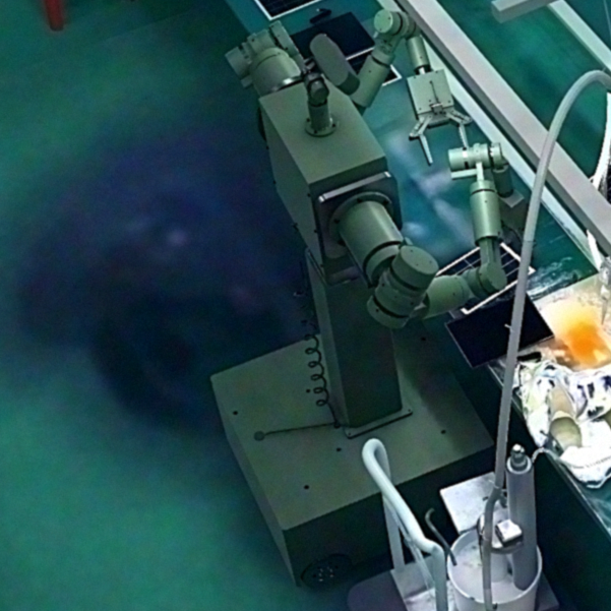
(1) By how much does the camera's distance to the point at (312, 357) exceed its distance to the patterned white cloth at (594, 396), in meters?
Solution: 0.77
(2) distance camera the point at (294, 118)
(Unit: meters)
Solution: 3.61
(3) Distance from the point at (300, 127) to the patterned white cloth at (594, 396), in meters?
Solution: 0.86
